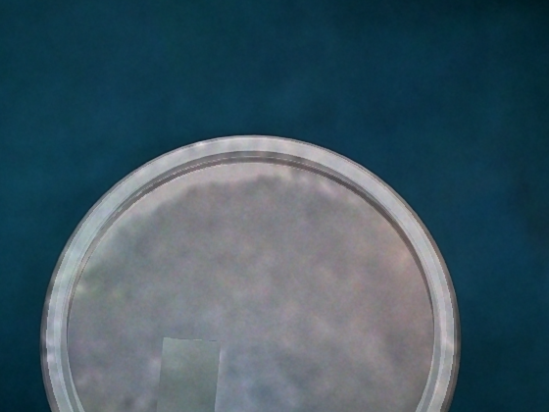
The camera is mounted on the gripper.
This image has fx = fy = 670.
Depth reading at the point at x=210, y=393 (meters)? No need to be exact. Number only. 0.14
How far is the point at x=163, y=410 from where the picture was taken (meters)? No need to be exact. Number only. 0.14
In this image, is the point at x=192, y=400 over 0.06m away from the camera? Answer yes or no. Yes.
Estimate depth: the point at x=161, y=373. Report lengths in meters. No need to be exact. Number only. 0.14
